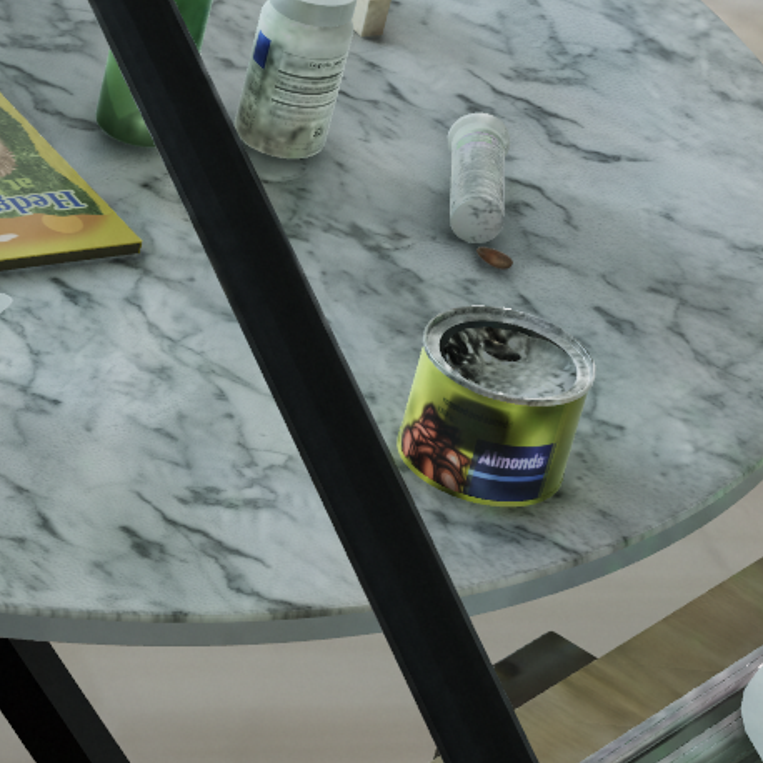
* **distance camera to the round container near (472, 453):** 2.31 m
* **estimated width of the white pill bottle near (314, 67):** 0.05 m
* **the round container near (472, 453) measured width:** 0.08 m
